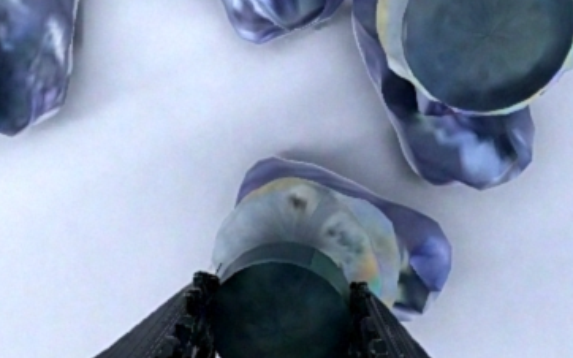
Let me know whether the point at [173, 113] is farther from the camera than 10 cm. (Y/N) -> Y
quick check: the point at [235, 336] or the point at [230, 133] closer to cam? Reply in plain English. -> Should be the point at [235, 336].
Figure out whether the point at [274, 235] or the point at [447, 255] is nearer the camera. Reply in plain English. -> The point at [274, 235] is in front.
